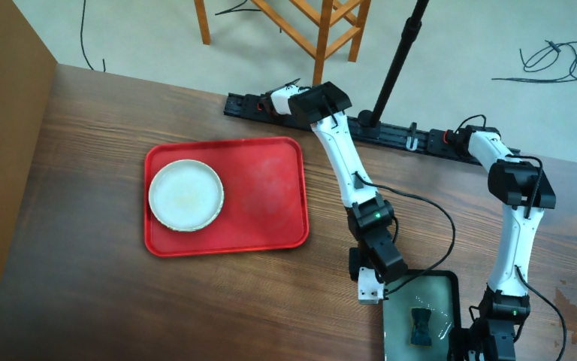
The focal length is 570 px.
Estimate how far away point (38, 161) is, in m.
1.481
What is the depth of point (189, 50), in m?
2.459
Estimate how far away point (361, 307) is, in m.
1.372
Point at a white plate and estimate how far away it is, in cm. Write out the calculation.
Pixel: (179, 181)
Edge pixels: (152, 211), (219, 178)
Span in pixels = √((219 − 152)² + (211 − 178)²) = 75 px
True span ≈ 18.5 cm
Distance = focal length × true span / span in pixels = 570 × 18.5 / 75 = 140.6 cm
